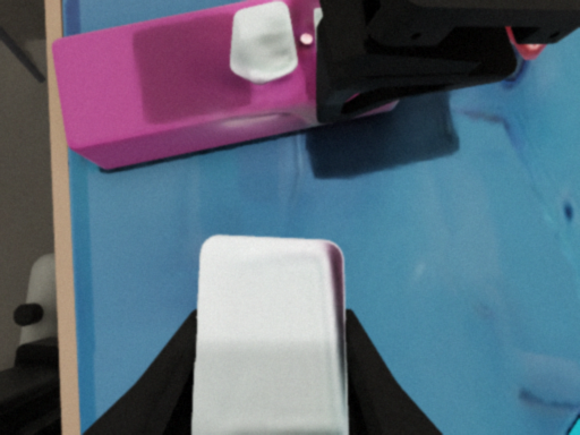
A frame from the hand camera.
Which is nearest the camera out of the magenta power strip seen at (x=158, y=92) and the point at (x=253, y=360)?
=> The point at (x=253, y=360) is in front.
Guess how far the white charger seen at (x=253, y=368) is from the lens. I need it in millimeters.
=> 105 millimeters.
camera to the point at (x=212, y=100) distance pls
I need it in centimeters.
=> Roughly 16.2 centimeters from the viewpoint.
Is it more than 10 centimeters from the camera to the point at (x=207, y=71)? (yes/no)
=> Yes.
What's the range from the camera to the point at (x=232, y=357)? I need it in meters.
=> Around 0.105 meters.
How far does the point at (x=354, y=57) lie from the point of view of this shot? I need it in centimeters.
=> 9.5 centimeters or so.
